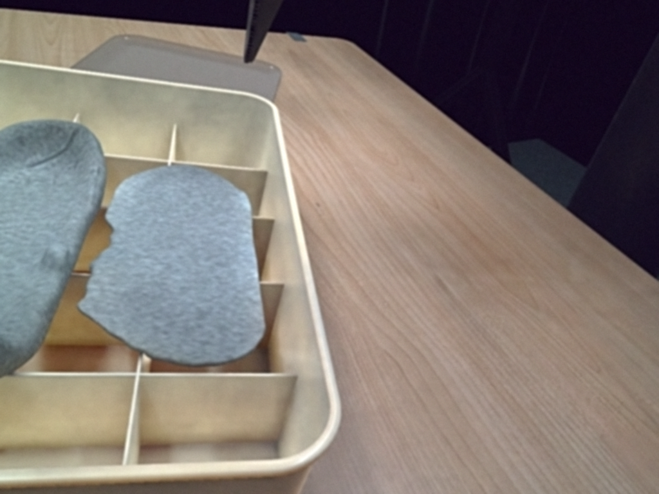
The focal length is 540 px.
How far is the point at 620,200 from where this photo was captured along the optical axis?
586mm

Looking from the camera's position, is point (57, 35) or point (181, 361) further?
point (57, 35)

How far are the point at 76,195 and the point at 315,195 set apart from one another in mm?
201

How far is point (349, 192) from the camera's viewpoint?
0.453 meters

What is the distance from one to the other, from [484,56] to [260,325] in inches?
68.18

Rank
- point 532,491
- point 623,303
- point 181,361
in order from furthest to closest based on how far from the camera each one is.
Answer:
point 623,303 > point 532,491 > point 181,361

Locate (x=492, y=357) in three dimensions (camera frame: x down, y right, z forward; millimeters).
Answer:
(67, 98, 323)

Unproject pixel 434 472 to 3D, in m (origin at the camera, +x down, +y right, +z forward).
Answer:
(0.106, 0.049, 0.252)

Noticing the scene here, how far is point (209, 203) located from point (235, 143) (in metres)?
0.109

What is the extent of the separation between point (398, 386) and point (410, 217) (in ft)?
0.597

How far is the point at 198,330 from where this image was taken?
0.221 meters

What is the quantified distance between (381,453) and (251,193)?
18.6 centimetres

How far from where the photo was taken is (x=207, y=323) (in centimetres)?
22.5

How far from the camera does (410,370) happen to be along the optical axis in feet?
0.989

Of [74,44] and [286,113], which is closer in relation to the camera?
[286,113]

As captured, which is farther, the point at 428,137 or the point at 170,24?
the point at 170,24

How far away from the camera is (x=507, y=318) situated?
35.7 cm

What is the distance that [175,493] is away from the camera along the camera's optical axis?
0.156 metres

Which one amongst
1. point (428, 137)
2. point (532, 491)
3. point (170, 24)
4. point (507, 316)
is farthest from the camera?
point (170, 24)

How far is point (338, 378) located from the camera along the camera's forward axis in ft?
0.939

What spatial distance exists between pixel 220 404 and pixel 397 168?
33.6 cm

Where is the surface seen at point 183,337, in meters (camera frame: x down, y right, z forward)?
(0.036, -0.059, 0.217)

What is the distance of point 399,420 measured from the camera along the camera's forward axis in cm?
27.2
